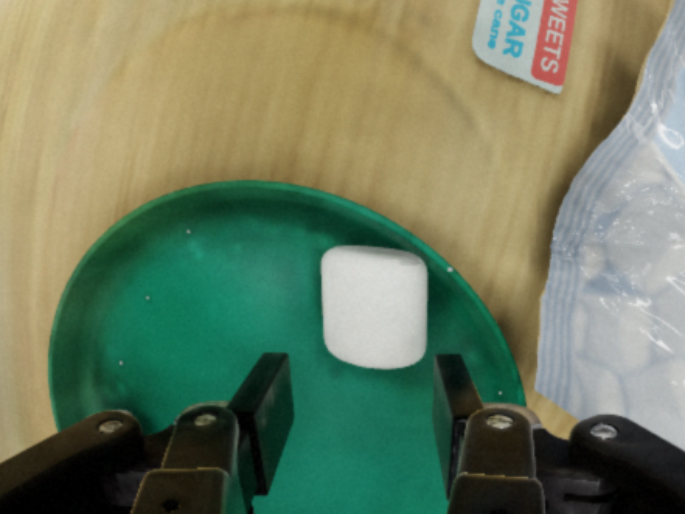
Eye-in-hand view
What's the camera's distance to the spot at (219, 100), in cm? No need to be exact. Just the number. 14
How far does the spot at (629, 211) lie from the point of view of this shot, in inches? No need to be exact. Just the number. 4
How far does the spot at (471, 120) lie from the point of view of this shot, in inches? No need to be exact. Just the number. 5
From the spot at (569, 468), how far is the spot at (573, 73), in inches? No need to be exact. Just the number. 5
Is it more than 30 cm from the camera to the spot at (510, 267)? Nope.
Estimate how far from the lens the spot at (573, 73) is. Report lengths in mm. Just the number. 127
